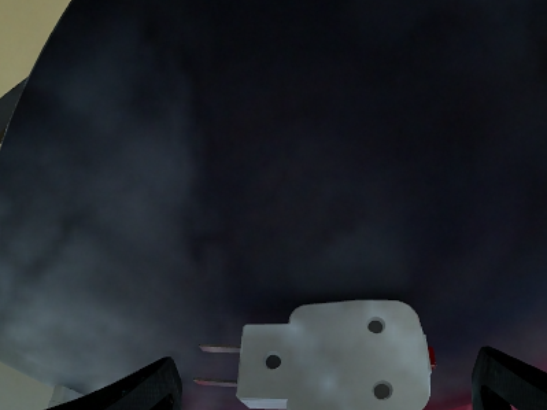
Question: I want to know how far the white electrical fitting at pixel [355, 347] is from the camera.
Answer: Approx. 3.6 inches

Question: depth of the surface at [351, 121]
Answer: Approx. 2.4 inches

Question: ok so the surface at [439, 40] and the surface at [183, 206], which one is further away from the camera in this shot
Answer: The surface at [183, 206]

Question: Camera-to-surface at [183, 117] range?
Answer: Approx. 2.5 inches

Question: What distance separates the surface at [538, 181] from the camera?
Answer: Approx. 2.6 inches

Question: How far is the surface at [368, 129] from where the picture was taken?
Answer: Approx. 2.5 inches

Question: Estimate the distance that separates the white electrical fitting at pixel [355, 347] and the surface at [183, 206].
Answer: Approx. 2.6 inches

